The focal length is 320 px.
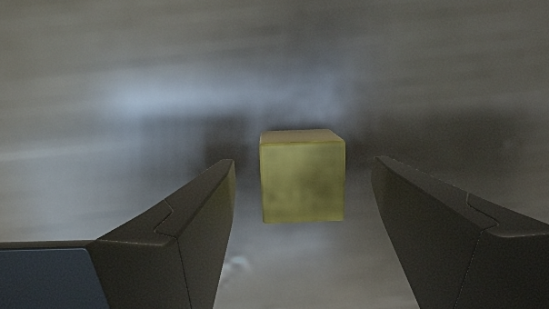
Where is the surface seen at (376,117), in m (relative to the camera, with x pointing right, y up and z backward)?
(0.040, 0.015, -0.126)

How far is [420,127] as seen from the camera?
5.02 inches

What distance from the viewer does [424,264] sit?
0.262ft

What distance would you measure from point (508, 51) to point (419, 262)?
0.308ft

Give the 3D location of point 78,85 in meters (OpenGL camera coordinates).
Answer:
(-0.073, 0.026, -0.121)

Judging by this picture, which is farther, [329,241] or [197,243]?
[329,241]

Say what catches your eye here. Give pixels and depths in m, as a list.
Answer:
- yellow block (302, 156): 0.101 m

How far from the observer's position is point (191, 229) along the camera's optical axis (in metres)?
0.07

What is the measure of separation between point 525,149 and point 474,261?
3.80 inches

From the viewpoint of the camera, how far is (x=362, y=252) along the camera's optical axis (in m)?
0.14

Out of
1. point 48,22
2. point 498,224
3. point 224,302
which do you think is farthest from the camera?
point 224,302

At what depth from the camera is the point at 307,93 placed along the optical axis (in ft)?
0.41

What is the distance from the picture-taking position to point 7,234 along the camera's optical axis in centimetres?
13.3

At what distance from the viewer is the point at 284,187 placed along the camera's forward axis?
0.337 ft

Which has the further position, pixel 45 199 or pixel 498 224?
pixel 45 199

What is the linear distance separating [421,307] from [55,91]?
0.14m

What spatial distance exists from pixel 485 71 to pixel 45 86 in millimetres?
167

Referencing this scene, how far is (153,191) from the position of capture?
0.13m
